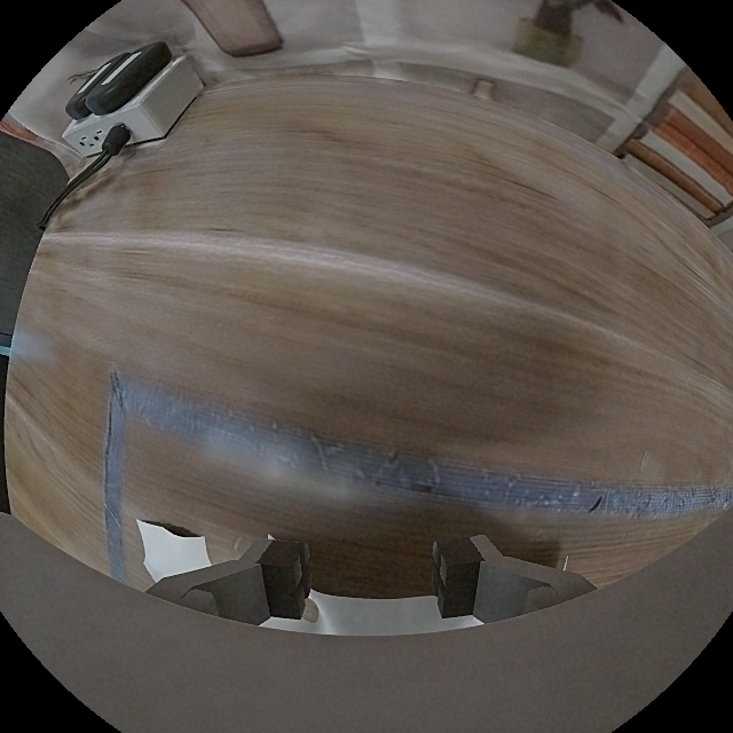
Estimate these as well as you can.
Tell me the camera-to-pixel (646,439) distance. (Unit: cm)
13.2 centimeters
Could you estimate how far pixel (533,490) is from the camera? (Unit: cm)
13.4 centimeters
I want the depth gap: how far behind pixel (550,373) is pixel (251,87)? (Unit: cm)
2.5 centimeters
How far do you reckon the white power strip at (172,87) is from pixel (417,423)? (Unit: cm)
30.9 centimeters
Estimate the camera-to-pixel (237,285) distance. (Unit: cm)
14.7 centimeters
